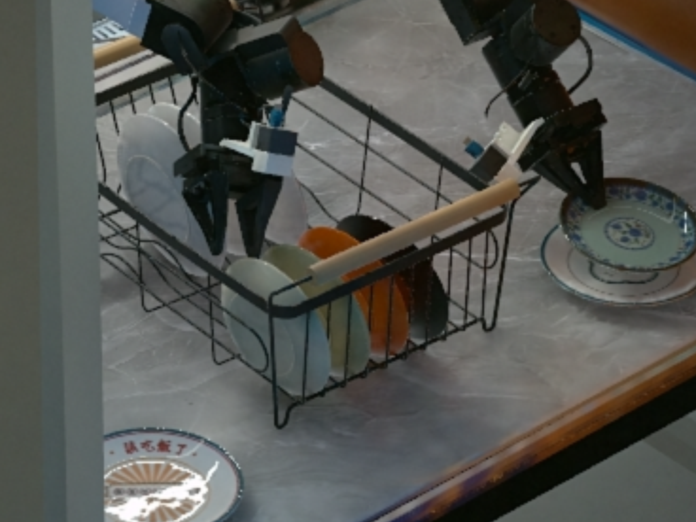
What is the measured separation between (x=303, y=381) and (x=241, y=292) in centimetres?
11.1

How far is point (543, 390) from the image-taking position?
458.7cm

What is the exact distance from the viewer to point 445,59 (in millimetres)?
5105

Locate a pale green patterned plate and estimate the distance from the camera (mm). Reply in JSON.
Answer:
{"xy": [628, 218], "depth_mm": 4759}

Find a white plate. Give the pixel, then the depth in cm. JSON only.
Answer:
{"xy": [159, 490], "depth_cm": 441.6}

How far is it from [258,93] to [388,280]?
22.6 cm

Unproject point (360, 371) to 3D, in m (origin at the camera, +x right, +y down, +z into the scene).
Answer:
(0.012, 0.110, 4.540)

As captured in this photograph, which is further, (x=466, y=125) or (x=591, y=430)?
(x=466, y=125)

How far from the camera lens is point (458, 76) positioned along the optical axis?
5.07 meters

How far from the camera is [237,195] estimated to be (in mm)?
4548

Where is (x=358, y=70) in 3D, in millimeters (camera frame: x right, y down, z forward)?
(12, -211, 5079)

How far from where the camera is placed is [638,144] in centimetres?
496.1

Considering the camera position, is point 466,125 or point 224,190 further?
point 466,125

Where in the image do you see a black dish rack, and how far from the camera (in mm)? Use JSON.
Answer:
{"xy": [487, 197], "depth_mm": 4502}

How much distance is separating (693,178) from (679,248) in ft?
0.64

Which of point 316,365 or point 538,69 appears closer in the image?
point 316,365

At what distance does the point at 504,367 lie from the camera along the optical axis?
4.61m

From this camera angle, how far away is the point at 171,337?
4.64 m

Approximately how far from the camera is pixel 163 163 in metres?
4.64

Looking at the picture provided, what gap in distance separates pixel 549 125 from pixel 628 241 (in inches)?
5.71
